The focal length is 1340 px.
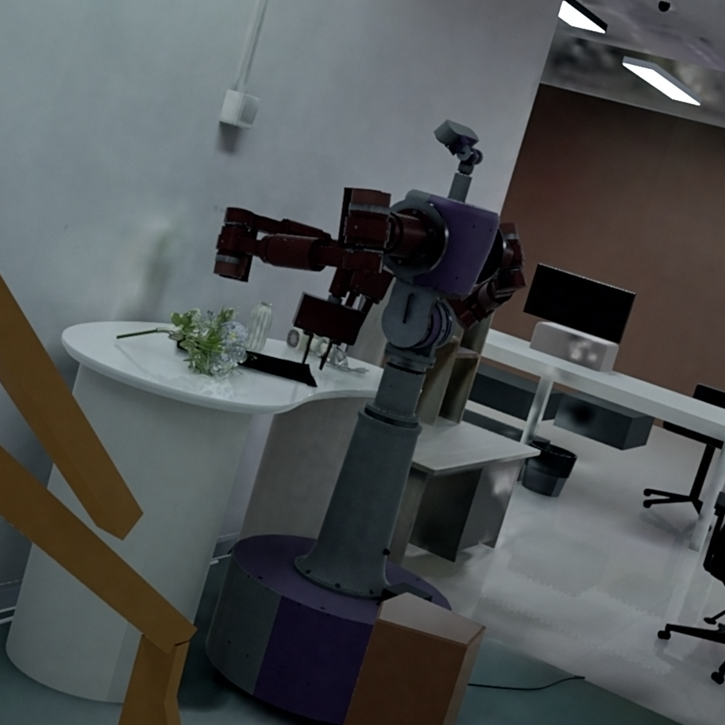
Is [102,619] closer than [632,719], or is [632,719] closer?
[102,619]

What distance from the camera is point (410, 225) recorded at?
2.920 meters

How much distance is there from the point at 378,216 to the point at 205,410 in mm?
556

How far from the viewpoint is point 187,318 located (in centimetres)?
302.8

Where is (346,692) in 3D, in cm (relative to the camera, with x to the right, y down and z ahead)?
(-3.6, 75.0, 304.8)

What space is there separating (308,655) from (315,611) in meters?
0.106

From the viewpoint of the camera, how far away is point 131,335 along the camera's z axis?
3.055m

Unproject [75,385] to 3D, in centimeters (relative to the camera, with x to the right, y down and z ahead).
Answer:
(-63.6, 5.1, 296.9)

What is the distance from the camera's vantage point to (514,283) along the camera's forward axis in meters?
3.446

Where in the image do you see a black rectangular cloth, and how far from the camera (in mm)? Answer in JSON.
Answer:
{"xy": [292, 371], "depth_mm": 3318}

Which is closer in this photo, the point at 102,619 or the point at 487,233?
the point at 102,619

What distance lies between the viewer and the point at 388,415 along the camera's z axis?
3.160 meters

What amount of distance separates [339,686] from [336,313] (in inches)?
35.42

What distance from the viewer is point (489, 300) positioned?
11.883 feet

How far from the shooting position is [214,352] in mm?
2976

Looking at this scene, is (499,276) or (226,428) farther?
(499,276)

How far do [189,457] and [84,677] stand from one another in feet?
1.775

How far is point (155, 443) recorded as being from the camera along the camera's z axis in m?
2.855
